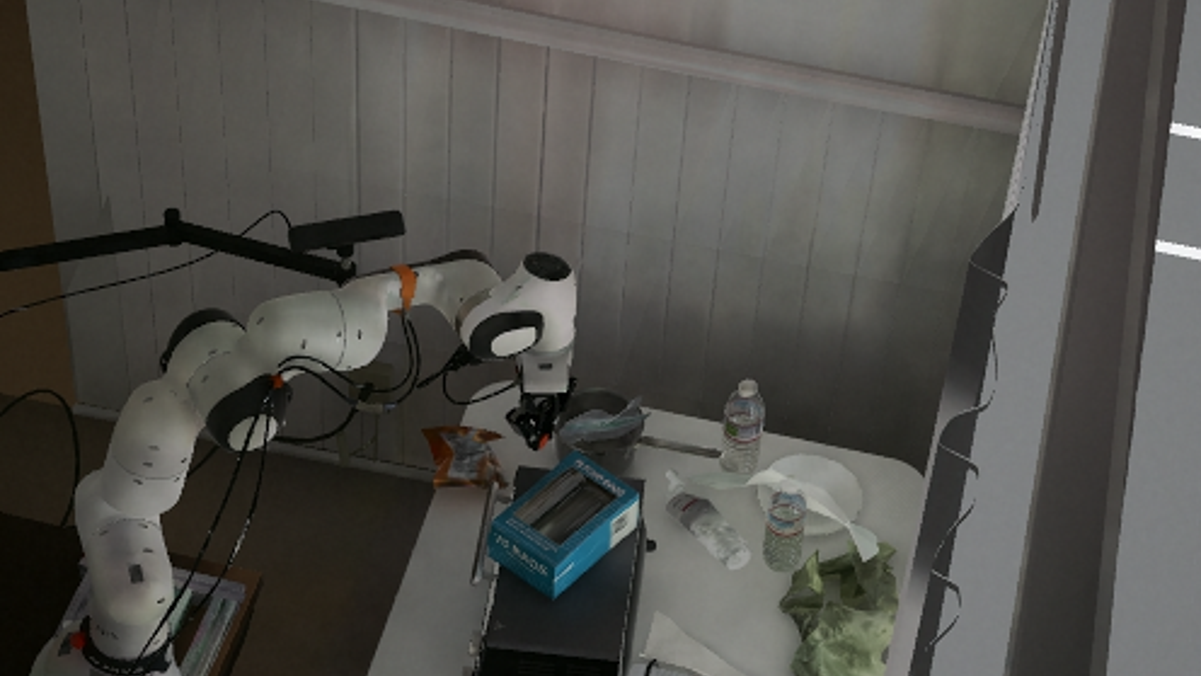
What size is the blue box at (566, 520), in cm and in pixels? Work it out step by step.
Physical size ≈ 21.3 cm
Edge pixels: (510, 570), (617, 477)
Apparent size = √((617 - 510)² + (570 - 477)²) = 142 px
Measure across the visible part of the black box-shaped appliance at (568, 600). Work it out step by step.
Physical size ≈ 22.9 cm
Edge pixels: (489, 591), (638, 608)
Apparent size = √((638 - 489)² + (608 - 591)²) = 150 px
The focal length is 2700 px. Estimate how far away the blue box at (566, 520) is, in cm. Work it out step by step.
Distance from the camera = focal length × physical size / apparent size = 2700 × 21.3 / 142 = 405.0 cm
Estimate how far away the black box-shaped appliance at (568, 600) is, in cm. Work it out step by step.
Distance from the camera = focal length × physical size / apparent size = 2700 × 22.9 / 150 = 412.2 cm
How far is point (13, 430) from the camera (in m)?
5.382
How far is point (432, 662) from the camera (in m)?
4.149
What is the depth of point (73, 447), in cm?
536.7
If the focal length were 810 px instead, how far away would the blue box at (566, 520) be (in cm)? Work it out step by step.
Distance from the camera = focal length × physical size / apparent size = 810 × 21.3 / 142 = 121.5 cm
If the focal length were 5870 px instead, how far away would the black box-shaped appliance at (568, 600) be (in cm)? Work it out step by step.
Distance from the camera = focal length × physical size / apparent size = 5870 × 22.9 / 150 = 896.2 cm
